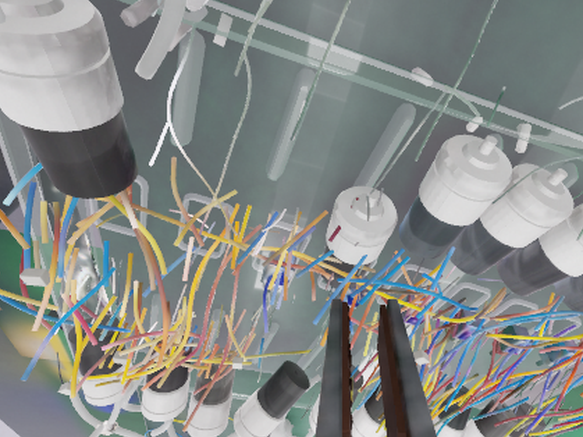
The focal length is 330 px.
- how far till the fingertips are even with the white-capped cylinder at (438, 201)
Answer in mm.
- 18 mm.
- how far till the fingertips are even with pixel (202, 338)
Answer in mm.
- 8 mm.
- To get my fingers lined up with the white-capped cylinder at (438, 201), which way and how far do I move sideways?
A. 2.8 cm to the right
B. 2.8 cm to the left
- A. 2.8 cm to the right
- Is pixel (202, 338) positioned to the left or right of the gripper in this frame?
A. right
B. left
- B. left
